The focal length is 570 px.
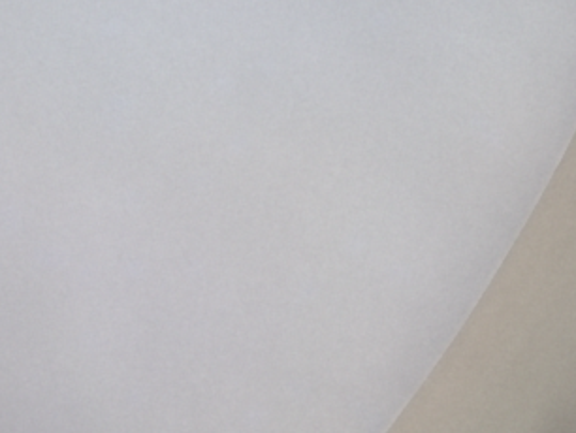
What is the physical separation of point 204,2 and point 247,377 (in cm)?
51.0

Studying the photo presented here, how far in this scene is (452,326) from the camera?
697 millimetres

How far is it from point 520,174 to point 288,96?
287mm

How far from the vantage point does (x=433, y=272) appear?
2.254 feet

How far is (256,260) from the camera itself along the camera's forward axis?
74.5 cm

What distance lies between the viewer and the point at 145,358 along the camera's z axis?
2.737 feet

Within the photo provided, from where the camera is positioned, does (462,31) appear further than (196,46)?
No

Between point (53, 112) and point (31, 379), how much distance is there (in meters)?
0.486

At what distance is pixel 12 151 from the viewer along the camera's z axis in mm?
804

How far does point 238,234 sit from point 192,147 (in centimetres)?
12.6

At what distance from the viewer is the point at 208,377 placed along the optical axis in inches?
31.99

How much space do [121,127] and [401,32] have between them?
38.5 cm

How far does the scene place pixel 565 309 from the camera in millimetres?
418

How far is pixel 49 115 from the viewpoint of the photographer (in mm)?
771

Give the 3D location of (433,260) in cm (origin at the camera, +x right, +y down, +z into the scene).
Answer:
(17.8, 5.2, 68.4)

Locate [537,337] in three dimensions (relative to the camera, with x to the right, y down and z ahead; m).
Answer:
(0.211, 0.097, 0.445)

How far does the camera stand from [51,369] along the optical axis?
89.8 cm

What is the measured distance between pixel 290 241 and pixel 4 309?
532mm

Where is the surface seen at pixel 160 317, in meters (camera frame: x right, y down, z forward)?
(-0.183, 0.146, 0.807)
